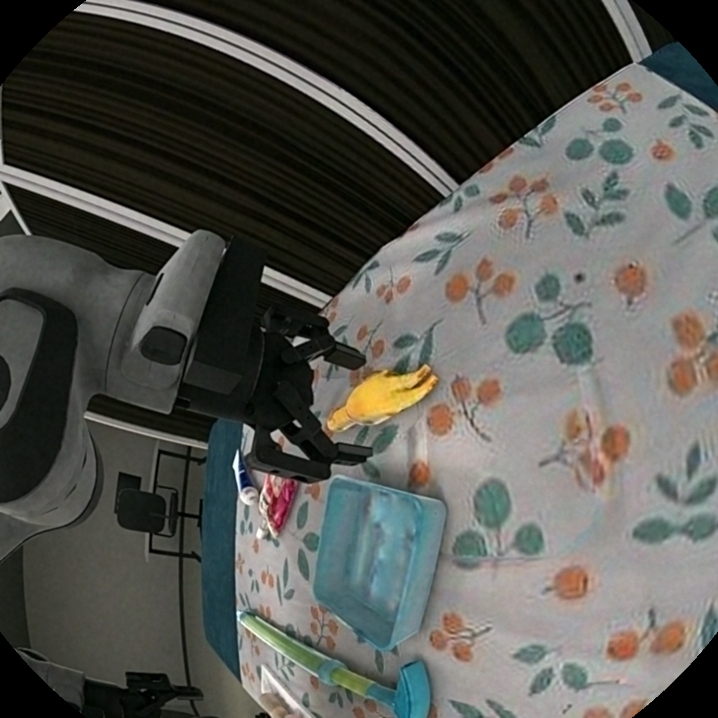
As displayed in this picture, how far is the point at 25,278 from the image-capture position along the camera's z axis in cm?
9.8

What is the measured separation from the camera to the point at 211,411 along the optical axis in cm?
19.0

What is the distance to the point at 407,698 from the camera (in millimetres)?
136

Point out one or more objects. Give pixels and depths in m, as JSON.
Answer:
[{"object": "red pouch", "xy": [277, 487], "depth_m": 0.405}, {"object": "yellow rubber chicken", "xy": [394, 394], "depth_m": 0.269}, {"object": "clear blue plastic box", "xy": [384, 601], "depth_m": 0.222}, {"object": "blue green toy", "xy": [323, 665], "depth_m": 0.211}]

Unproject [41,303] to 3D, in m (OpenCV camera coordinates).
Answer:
(-0.157, -0.027, 0.094)

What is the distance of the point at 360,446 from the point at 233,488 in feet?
1.66

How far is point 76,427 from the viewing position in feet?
0.35

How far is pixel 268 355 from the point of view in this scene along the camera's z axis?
0.23m

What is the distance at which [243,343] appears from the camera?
14.3cm

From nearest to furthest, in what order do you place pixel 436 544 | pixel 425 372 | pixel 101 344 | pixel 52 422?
pixel 52 422 → pixel 101 344 → pixel 436 544 → pixel 425 372

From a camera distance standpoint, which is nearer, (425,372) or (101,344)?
(101,344)

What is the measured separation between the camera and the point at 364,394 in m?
0.28

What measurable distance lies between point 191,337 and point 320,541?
0.756 feet

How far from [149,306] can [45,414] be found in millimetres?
76

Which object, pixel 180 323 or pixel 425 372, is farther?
pixel 425 372

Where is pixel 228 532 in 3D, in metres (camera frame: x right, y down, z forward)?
(-0.288, 0.385, 0.573)

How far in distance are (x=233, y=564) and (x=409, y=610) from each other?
516 millimetres

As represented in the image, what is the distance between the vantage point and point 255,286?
0.537 feet
